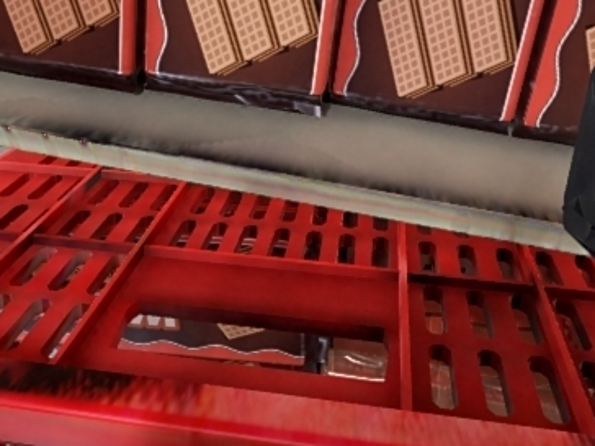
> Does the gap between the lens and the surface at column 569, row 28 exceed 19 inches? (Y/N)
N
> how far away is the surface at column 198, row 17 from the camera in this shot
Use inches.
12.8
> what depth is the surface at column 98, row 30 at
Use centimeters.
32.3
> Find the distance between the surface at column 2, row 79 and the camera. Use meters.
0.338
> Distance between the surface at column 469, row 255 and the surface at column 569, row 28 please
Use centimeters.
10.6
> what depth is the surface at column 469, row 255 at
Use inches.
12.7
